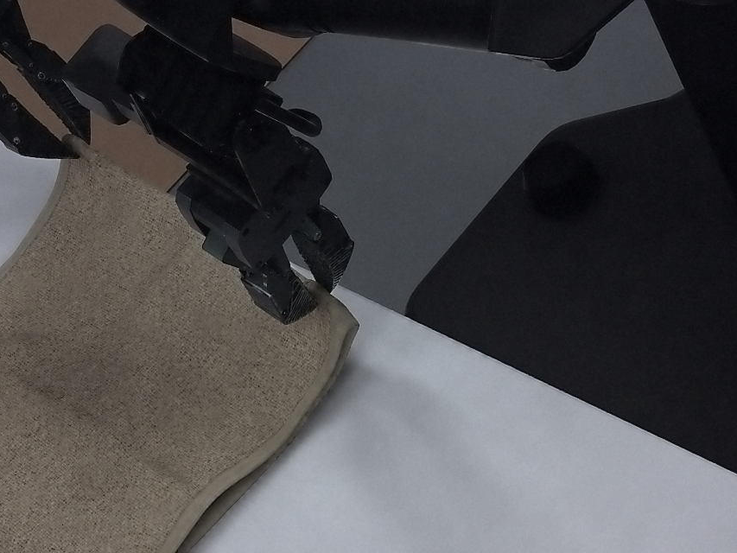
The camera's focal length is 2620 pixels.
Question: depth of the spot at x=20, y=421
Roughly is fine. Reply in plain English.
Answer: Looking through the camera, the spot at x=20, y=421 is about 6 feet away.

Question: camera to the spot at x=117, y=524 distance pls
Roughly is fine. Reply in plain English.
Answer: From the viewpoint of this photo, the spot at x=117, y=524 is 6 feet away.

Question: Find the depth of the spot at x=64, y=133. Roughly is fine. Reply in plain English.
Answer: Along the camera's viewing axis, the spot at x=64, y=133 is 11 feet out.

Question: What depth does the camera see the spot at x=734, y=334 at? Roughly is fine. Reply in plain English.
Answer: The distance from the camera to the spot at x=734, y=334 is 7 feet.

